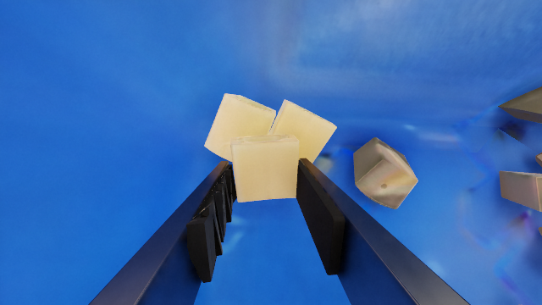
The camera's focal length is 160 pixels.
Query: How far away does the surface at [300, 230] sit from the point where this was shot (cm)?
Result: 12.9 cm
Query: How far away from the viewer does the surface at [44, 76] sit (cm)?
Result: 6.4 cm
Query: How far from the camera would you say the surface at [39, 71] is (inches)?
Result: 2.5 in
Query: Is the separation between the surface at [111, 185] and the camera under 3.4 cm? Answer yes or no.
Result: no
